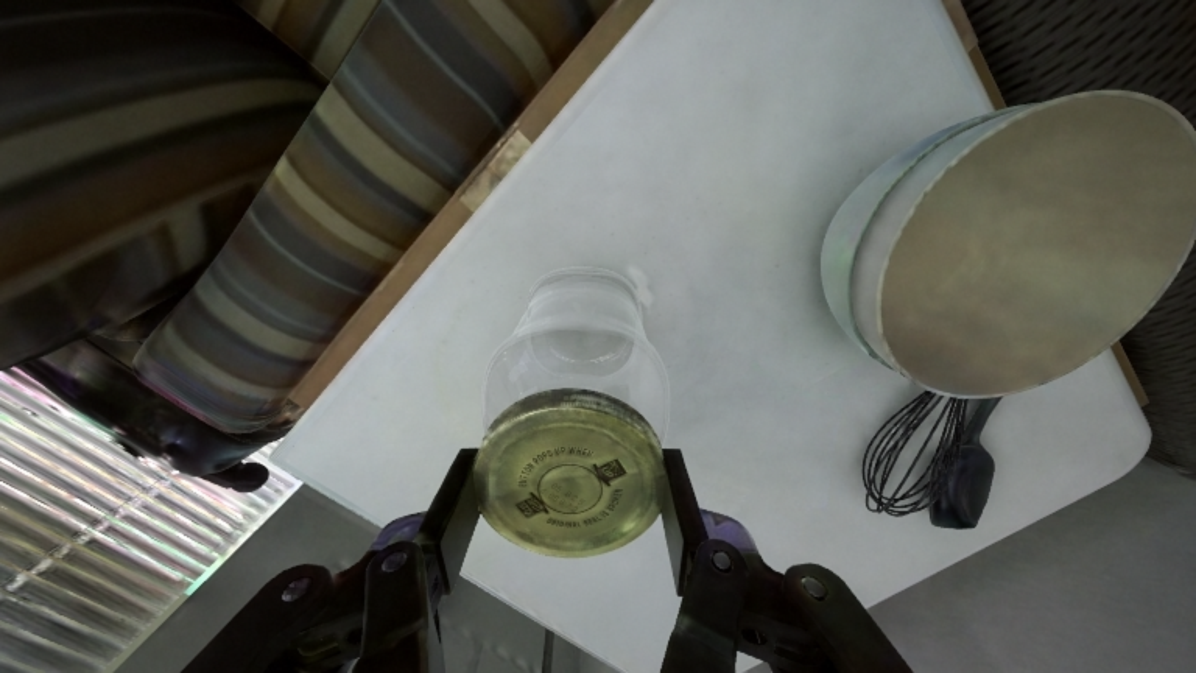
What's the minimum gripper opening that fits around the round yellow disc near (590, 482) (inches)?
2.4 in
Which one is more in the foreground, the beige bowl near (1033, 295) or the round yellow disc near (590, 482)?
the round yellow disc
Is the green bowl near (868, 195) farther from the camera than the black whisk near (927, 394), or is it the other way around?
the black whisk
